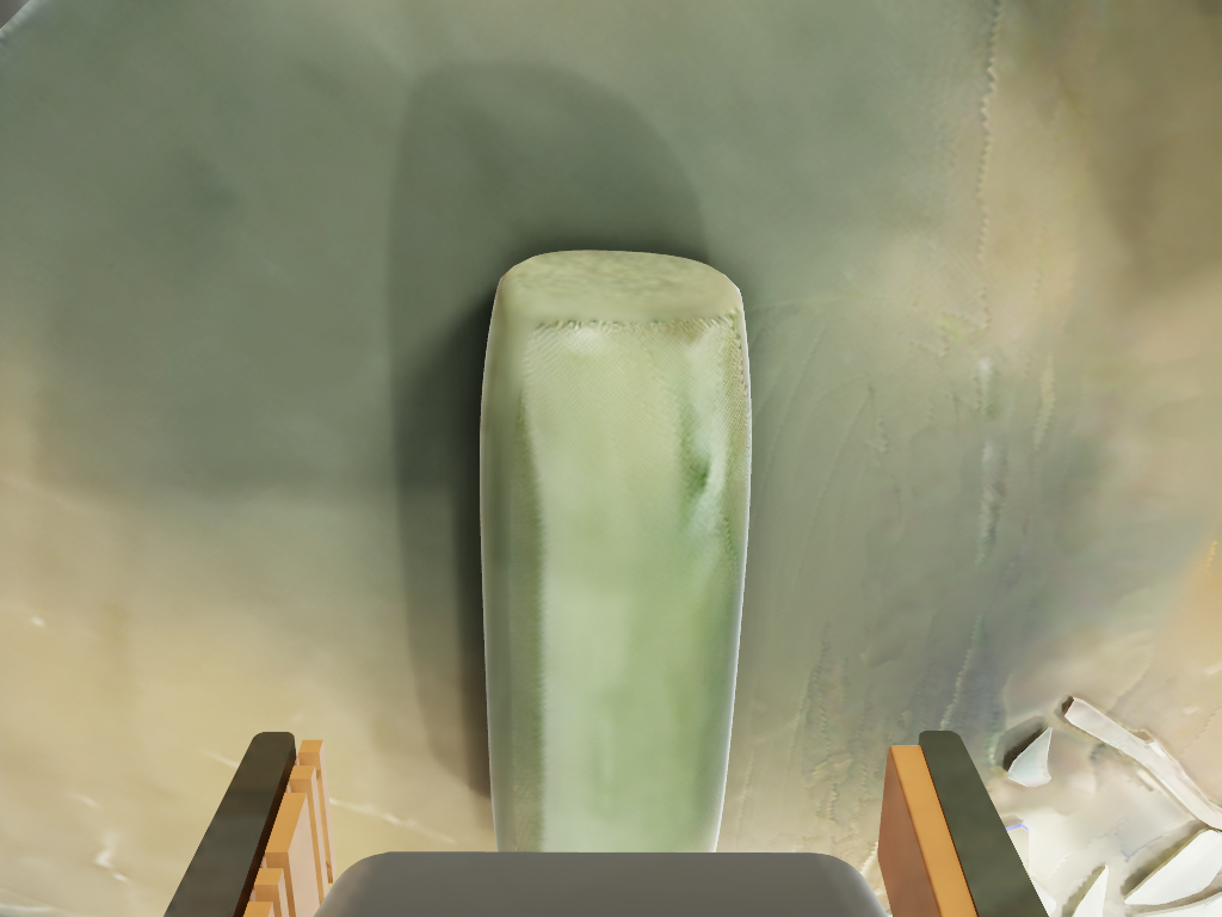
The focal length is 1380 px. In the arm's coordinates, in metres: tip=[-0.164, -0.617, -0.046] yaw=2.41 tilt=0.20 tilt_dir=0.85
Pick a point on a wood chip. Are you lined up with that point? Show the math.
Wood chip: pixel (1195, 869)
Going straight down, the gripper lands at: (606, 494)
Gap right in the picture ≈ 0.108 m
Gap up in the picture ≈ -0.102 m
Picture right, in the arm's axes = (cos(yaw), sin(yaw)) = (cos(2.41), sin(2.41)) = (-0.744, 0.668)
Picture up, in the arm's axes = (-sin(yaw), cos(yaw)) = (-0.668, -0.744)
Move = gap right × picture right + gap up × picture up = 0.108 × (-0.744, 0.668) + (-0.102) × (-0.668, -0.744) = (-0.012, 0.148) m
Target = tip + move = (-0.164, -0.617) + (-0.012, 0.148) = (-0.176, -0.469) m
Length of the move = √((-0.012)² + 0.148²) = 0.148 m
Lined up (within 0.02 m)? 0.148 ≥ 0.02, so no
